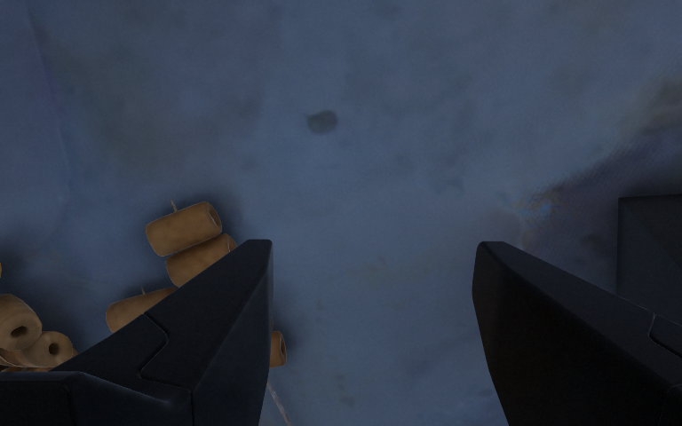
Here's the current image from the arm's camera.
**Measure how far the point at column 674, row 221 is from the gripper's fingertips. (Unit: m) Leave out the unit.**
0.235

**I need to point straight at the point at column 657, row 301. How much left/right, how much up/down, in m?**
0.134 right, 0.095 down

**How far should I advance the hand so its fingertips are level with the point at column 186, row 242, in m? Leave out the unit.**
0.226

